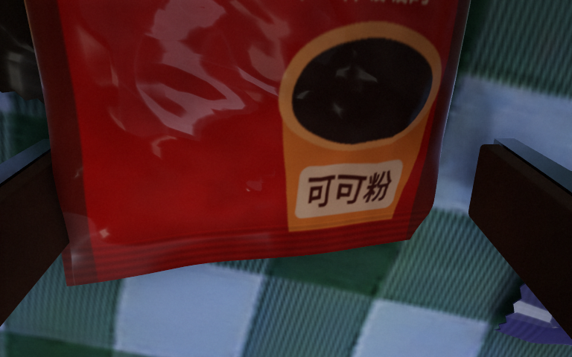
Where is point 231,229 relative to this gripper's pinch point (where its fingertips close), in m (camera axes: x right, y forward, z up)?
(-0.010, 0.001, -0.009)

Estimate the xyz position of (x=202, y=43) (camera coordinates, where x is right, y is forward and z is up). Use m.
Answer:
(-0.012, 0.063, 0.019)

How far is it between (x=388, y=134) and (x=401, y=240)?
1.21 inches

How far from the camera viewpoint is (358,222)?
0.093 m

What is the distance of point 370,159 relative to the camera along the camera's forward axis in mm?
81

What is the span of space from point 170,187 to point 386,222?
0.152 ft

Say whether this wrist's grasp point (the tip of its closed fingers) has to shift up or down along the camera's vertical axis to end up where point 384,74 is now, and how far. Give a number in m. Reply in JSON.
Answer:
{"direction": "up", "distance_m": 0.017}

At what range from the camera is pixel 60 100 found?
0.065 meters

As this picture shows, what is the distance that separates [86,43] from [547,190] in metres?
0.067

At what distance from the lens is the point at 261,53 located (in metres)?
0.065

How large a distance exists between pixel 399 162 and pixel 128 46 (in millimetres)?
52

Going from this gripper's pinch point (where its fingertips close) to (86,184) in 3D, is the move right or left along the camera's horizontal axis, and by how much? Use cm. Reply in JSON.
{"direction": "left", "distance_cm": 3.2}

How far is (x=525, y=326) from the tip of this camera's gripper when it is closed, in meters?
0.067

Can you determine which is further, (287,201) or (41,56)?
(287,201)

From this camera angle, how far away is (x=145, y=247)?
0.083m

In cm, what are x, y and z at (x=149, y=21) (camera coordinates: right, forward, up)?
(-1.8, 6.0, 2.1)

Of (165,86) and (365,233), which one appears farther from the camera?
(365,233)

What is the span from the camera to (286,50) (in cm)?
6.5

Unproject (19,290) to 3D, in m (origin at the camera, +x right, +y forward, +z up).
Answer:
(-0.038, 0.063, -0.016)

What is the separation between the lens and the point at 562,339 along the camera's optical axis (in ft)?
0.332

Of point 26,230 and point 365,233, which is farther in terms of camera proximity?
point 365,233

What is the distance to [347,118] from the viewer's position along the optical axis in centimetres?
7.3

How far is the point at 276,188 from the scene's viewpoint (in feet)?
0.262

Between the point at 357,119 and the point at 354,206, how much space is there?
2.2 cm

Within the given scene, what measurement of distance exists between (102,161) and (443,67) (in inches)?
2.32
